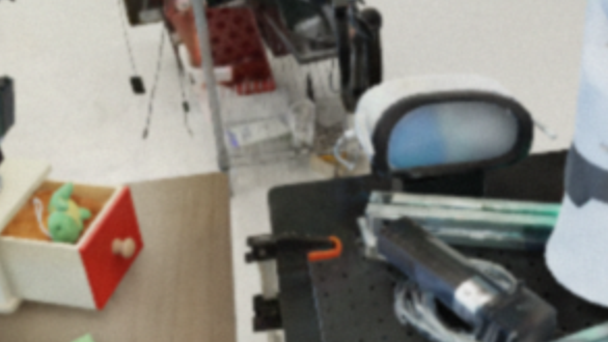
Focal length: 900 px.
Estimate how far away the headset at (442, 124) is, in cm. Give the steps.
Real size ≈ 21.1 cm
Endpoints: (344, 133), (535, 116)
Size in the image = √((535 - 344)² + (133 - 116)²) = 192 px
Depth = focal length × real size / size in the image = 900 × 21.1 / 192 = 98.9 cm
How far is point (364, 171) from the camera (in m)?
2.425
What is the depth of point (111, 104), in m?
2.836
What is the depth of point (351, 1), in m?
1.066
